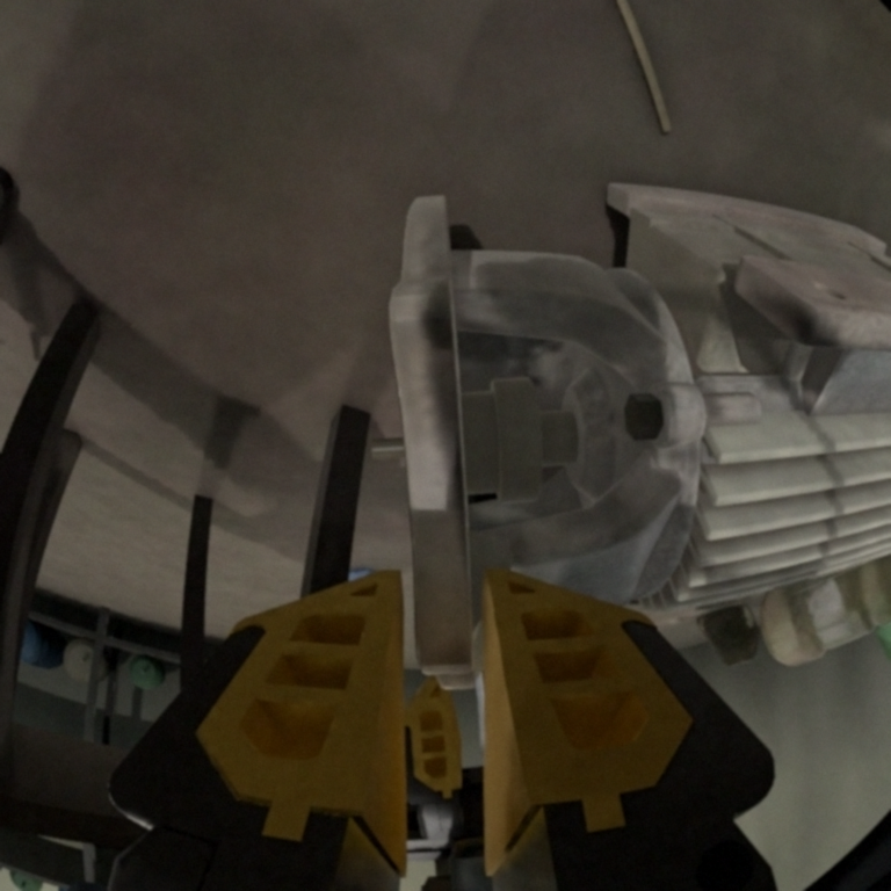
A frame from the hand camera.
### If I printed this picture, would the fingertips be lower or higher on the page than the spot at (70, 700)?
The fingertips are higher in the picture.

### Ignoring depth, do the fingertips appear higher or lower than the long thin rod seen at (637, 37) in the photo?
In the photo, the fingertips appear lower than the long thin rod seen at (637, 37).

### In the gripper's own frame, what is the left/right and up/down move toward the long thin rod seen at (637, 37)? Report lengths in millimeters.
The gripper should go 81 mm right and 160 mm up.

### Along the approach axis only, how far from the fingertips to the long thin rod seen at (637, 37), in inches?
Still 4.6 in.

